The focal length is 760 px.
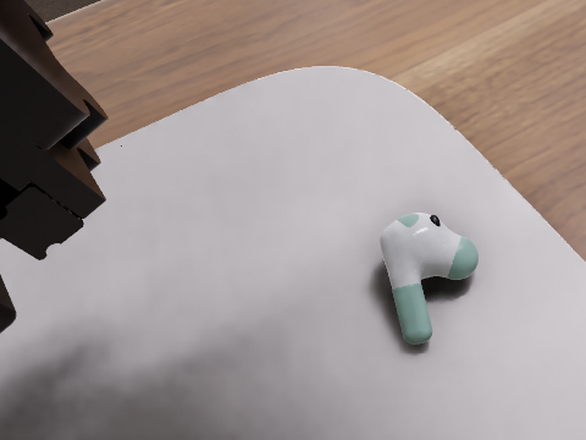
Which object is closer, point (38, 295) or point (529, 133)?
point (38, 295)

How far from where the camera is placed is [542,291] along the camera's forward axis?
0.181m

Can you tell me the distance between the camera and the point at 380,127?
21.4cm

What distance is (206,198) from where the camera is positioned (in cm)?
21.2

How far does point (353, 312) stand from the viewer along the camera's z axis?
18.9 centimetres

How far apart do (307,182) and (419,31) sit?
0.309ft

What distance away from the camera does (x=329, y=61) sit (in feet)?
0.876

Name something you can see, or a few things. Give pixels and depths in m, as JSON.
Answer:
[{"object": "earbud", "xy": [421, 246], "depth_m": 0.180}]

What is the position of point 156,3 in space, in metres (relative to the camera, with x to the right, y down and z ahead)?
(-0.053, -0.084, 0.299)

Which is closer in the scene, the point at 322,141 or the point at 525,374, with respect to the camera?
the point at 525,374

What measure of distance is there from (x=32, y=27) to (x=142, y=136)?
0.441 ft

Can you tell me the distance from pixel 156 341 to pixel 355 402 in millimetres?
52

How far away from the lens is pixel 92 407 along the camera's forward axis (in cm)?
18.2

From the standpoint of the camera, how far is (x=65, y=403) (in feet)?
0.602

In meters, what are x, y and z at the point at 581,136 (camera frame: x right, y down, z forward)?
(0.089, -0.026, 0.233)

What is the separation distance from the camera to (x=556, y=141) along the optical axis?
0.233 meters

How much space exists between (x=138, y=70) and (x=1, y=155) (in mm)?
206

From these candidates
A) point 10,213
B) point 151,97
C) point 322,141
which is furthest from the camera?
point 151,97
